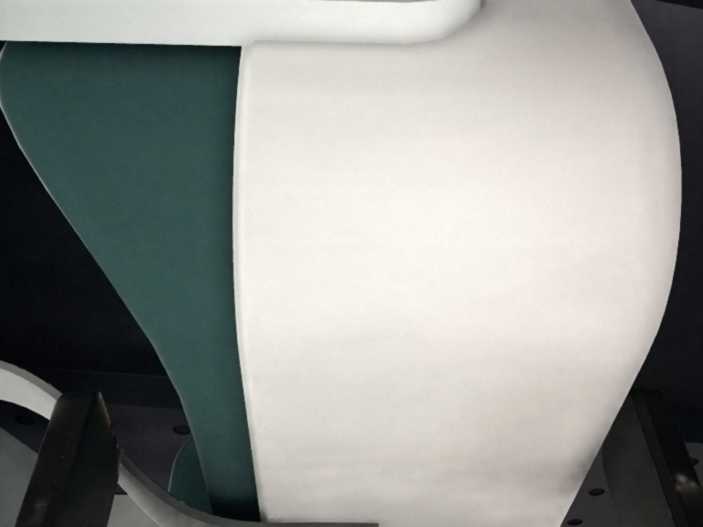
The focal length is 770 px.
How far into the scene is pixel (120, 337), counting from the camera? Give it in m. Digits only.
0.236
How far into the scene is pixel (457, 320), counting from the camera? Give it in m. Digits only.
0.097
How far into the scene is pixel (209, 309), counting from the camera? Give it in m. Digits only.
0.100
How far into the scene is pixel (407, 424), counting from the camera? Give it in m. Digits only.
0.111
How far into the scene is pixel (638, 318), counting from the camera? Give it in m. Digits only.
0.097
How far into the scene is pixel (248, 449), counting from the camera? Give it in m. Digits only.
0.124
